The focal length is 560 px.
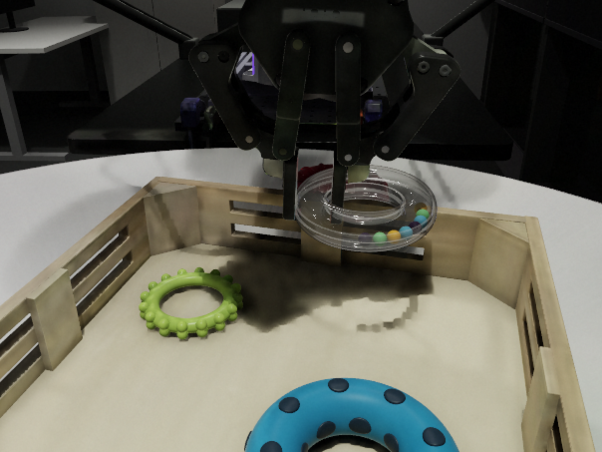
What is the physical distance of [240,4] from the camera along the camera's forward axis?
4.909ft

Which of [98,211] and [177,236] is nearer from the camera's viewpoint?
[177,236]

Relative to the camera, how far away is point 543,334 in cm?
28.4

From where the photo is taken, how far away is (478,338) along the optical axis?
0.350 metres

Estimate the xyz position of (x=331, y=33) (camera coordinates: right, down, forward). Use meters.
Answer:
(0.015, -0.093, 0.271)

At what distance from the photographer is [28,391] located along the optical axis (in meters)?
0.306

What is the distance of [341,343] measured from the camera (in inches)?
13.56

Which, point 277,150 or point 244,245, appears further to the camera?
point 244,245

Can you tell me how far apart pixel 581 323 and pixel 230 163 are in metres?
0.374

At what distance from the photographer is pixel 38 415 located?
291 mm

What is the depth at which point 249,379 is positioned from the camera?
317 millimetres

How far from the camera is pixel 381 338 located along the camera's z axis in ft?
1.145

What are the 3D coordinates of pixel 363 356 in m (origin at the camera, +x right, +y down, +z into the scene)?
(0.037, 0.077, 0.334)

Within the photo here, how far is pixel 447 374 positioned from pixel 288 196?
0.443ft

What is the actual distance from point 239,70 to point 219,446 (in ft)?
2.599

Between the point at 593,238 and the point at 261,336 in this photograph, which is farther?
the point at 593,238

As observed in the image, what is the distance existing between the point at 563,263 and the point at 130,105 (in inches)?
28.26
